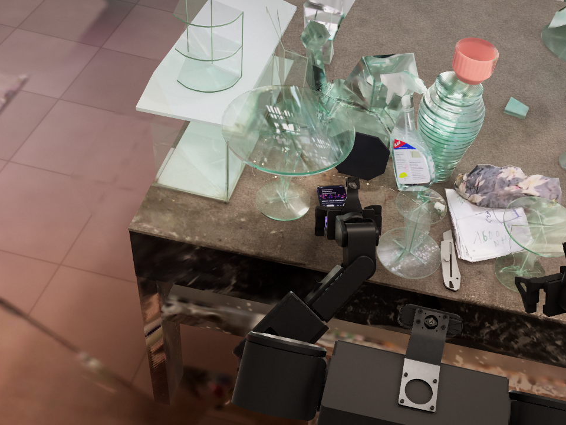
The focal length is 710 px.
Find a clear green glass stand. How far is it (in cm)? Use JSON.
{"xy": [406, 254], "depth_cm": 161.2}
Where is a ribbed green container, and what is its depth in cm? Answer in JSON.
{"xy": [473, 62], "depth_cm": 159.6}
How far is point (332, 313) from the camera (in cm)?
139.0
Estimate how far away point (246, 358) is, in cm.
101.9
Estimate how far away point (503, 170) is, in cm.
172.6
